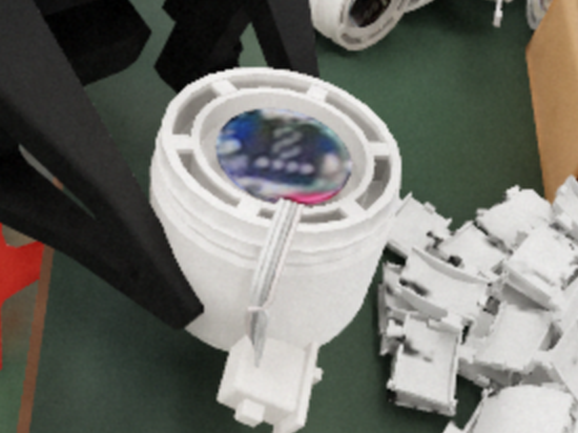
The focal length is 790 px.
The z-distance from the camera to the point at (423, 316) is 268mm.
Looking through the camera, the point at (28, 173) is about 204mm away.
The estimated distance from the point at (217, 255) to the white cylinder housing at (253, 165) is 21mm.
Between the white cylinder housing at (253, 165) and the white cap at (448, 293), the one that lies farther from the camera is the white cap.
